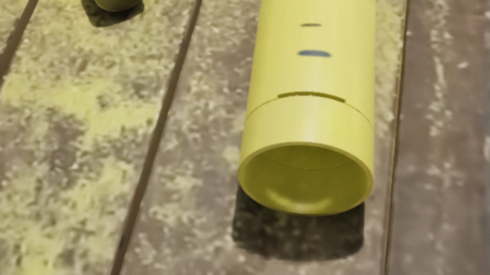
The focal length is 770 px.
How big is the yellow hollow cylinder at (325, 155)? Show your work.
Physical size ≈ 4.9 cm
Opposite edges: (240, 153), (374, 157)
Apparent size = √((374 - 240)² + (157 - 153)²) = 134 px
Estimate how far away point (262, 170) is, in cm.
31.5
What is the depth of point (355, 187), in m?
0.306
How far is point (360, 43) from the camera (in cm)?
31.0
